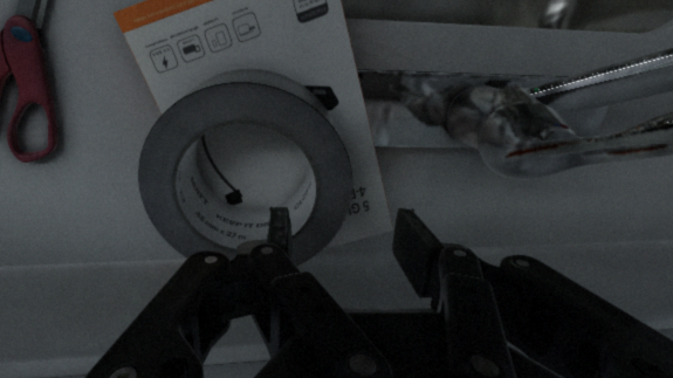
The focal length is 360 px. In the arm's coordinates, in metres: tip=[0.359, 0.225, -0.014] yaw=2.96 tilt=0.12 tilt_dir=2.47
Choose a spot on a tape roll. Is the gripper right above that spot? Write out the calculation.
Tape roll: pixel (289, 114)
Spot straight below the gripper: (326, 199)
Gap right in the image ≈ -0.022 m
Gap up in the image ≈ 0.048 m
Image right, in the arm's axes = (cos(yaw), sin(yaw)) = (cos(2.96), sin(2.96)) = (-0.984, 0.181)
Image up, in the arm's axes = (-sin(yaw), cos(yaw)) = (-0.181, -0.984)
Move = gap right × image right + gap up × image up = -0.022 × (-0.984, 0.181) + 0.048 × (-0.181, -0.984) = (0.013, -0.051) m
Target = tip + move = (0.359, 0.225) + (0.013, -0.051) = (0.372, 0.174) m
Length of the move = √(0.013² + (-0.051)²) = 0.053 m
Lined up (within 0.02 m)? 0.053 ≥ 0.02, so no
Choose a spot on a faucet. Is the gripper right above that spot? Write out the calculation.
Faucet: pixel (596, 93)
Spot straight below the gripper: (326, 199)
Gap right in the image ≈ 0.175 m
Gap up in the image ≈ 0.055 m
Image right, in the arm's axes = (cos(yaw), sin(yaw)) = (cos(2.96), sin(2.96)) = (-0.984, 0.181)
Image up, in the arm's axes = (-sin(yaw), cos(yaw)) = (-0.181, -0.984)
Move = gap right × image right + gap up × image up = 0.175 × (-0.984, 0.181) + 0.055 × (-0.181, -0.984) = (-0.182, -0.022) m
Target = tip + move = (0.359, 0.225) + (-0.182, -0.022) = (0.177, 0.203) m
Length of the move = √((-0.182)² + (-0.022)²) = 0.183 m
Lined up (within 0.02 m)? 0.183 ≥ 0.02, so no
